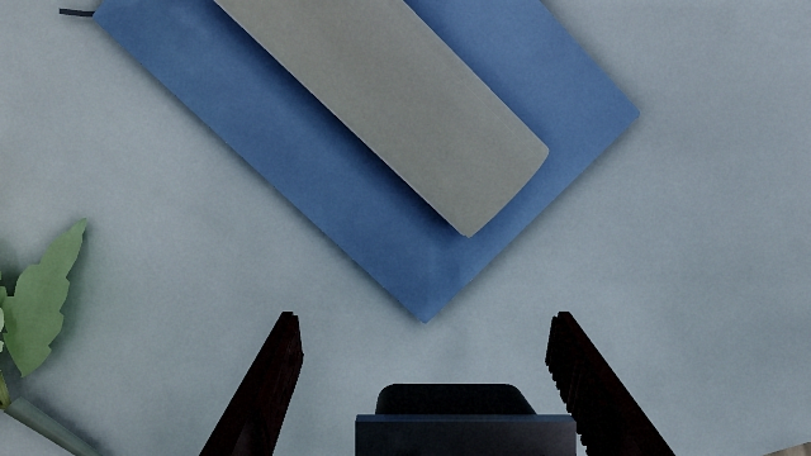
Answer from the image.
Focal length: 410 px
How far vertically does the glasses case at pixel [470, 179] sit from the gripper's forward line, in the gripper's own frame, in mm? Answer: 49 mm up
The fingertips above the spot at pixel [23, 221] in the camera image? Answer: no
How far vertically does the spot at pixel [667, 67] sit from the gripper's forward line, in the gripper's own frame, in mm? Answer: 90 mm up
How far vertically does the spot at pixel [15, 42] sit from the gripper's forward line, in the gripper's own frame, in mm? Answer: 102 mm up
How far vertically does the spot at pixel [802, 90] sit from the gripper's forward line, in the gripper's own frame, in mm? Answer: 80 mm up
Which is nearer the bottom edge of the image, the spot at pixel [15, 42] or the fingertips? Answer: the fingertips
